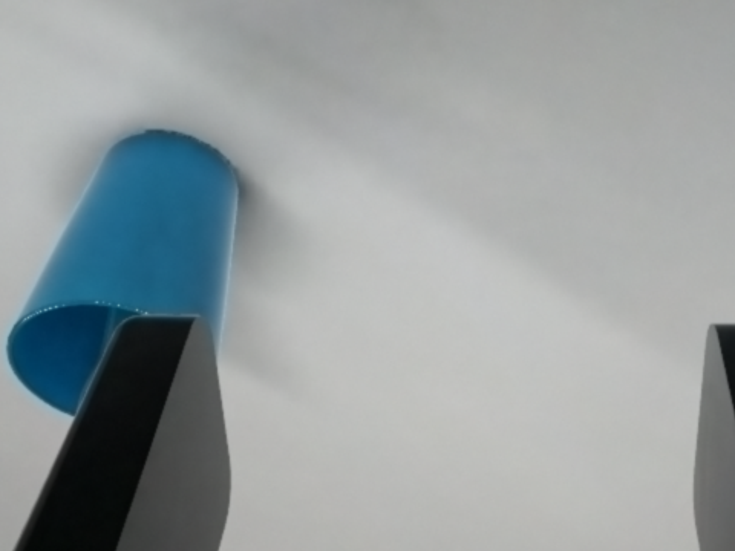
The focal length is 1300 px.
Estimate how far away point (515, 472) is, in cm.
37.6
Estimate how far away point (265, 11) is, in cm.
26.4
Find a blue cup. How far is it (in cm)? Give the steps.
Pixel: (137, 195)
Opposite edges: (58, 239), (223, 325)
Span in pixels = sqrt((223 - 58)^2 + (325 - 239)^2) = 186 px
Actual span: about 3.8 cm
Distance from the camera = focal length * actual span / span in pixels = 1300 * 3.8 / 186 = 26.6 cm
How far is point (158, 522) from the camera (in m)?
0.10
